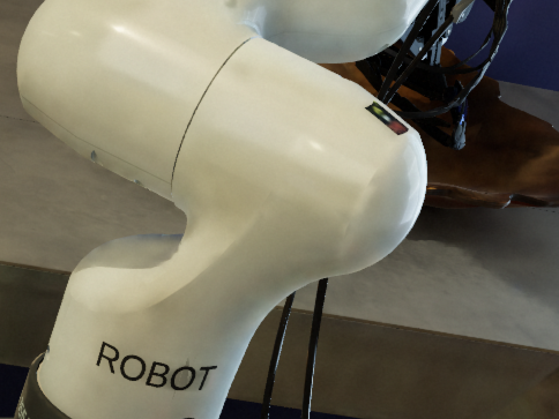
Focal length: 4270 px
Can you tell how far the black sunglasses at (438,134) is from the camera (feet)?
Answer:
10.8 feet from the camera.
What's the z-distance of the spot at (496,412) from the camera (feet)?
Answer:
It's roughly 10.4 feet from the lens.
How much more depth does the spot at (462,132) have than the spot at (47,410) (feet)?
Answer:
Depth difference is 2.5 feet.
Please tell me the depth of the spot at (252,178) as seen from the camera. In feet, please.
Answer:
Its depth is about 8.0 feet.
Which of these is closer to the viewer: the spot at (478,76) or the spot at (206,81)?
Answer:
The spot at (206,81), it seems.
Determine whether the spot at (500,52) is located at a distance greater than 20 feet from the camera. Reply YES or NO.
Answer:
NO.
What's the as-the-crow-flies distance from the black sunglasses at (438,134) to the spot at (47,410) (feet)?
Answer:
Around 2.7 feet, point to point.
